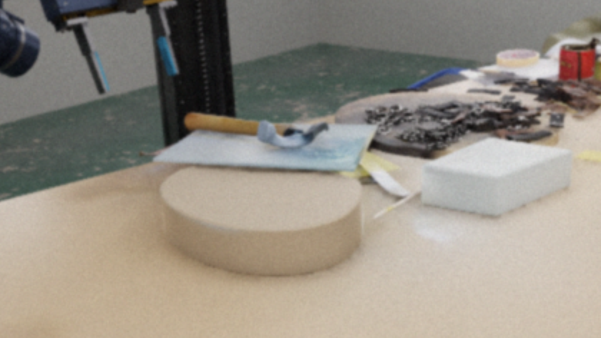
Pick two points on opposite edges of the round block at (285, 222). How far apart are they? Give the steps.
Physical span ≈ 21.1 cm
Edge pixels: (163, 216), (363, 226)
Apparent span = sqrt((363 - 163)^2 + (226 - 216)^2) = 200 px
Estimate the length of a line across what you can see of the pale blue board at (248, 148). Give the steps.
Physical span ≈ 25.3 cm
Edge pixels: (168, 148), (367, 148)
Apparent span = 367 - 168 = 199 px
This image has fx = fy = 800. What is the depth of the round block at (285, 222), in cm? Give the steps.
Distance from the camera = focal length * physical span / apparent span = 800 * 21.1 / 200 = 84.4 cm
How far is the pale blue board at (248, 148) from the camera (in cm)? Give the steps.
Distance from the camera = focal length * physical span / apparent span = 800 * 25.3 / 199 = 101.7 cm
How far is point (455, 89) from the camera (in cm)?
147.8
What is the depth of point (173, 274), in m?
0.798
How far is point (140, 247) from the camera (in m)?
0.861
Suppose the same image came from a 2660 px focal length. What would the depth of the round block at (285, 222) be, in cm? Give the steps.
Distance from the camera = focal length * physical span / apparent span = 2660 * 21.1 / 200 = 280.6 cm
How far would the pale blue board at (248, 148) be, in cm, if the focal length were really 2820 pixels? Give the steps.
Distance from the camera = focal length * physical span / apparent span = 2820 * 25.3 / 199 = 358.5 cm
